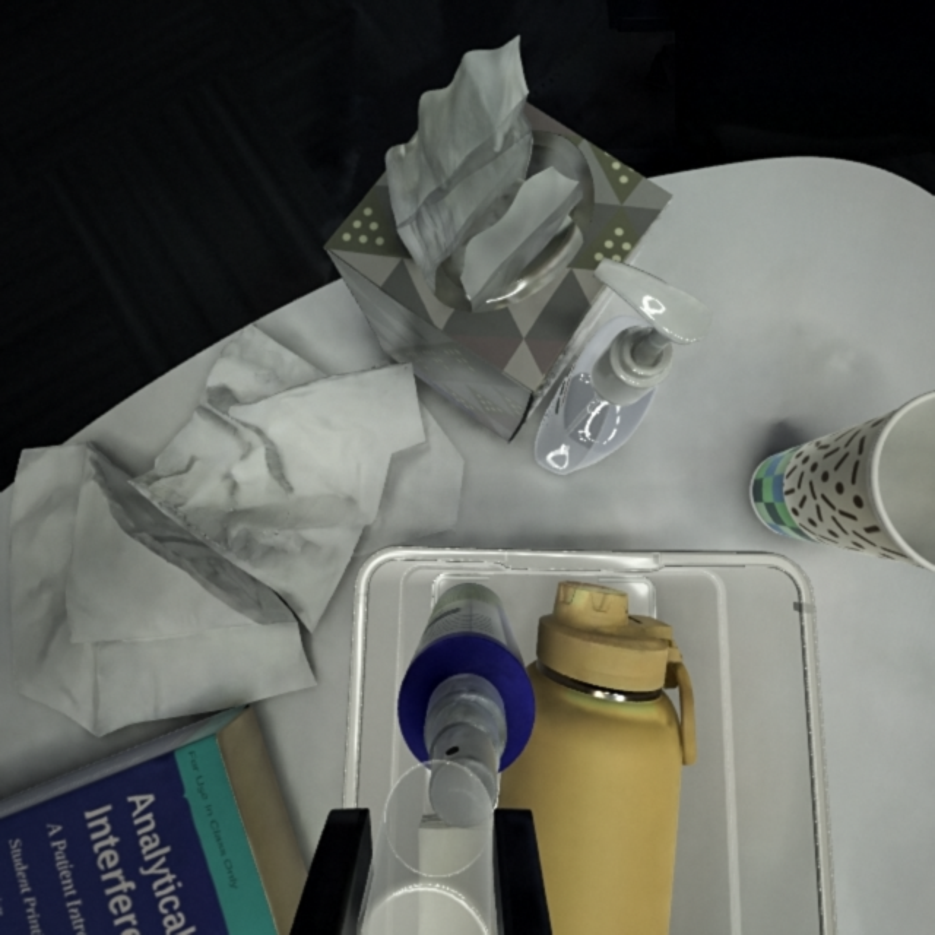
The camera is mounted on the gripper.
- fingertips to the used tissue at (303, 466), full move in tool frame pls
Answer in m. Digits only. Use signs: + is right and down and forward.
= (-0.103, -0.023, 0.227)
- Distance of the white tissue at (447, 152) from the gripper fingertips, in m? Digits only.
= 0.191
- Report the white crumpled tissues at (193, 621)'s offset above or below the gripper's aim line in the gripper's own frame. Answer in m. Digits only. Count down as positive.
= 0.062
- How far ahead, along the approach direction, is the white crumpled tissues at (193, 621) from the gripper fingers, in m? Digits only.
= 0.179
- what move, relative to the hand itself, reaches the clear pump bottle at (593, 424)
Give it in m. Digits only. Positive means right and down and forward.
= (0.066, -0.061, 0.145)
